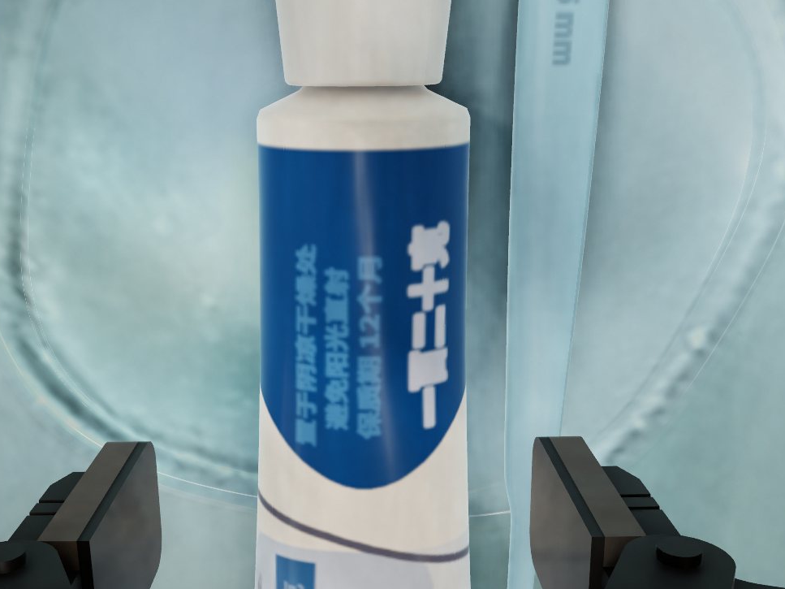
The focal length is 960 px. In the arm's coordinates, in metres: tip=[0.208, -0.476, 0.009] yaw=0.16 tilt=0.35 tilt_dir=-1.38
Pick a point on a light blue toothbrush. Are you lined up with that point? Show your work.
Light blue toothbrush: at (549, 2)
Going straight down, the gripper lands at: (343, 437)
Error right in the picture ≈ 0.036 m
Error up in the picture ≈ 0.060 m
Picture right, in the arm's axes = (cos(yaw), sin(yaw)) = (cos(0.16), sin(0.16)) = (0.987, 0.159)
Picture up, in the arm's axes = (-sin(yaw), cos(yaw)) = (-0.159, 0.987)
Move = error right × picture right + error up × picture up = 0.036 × (0.987, 0.159) + 0.060 × (-0.159, 0.987) = (0.026, 0.065) m
Target = tip + move = (0.208, -0.476) + (0.026, 0.065) = (0.234, -0.411) m
Distance to move = √(0.026² + 0.065²) = 0.070 m
Lined up (within 0.02 m)? 0.070 ≥ 0.02, so no
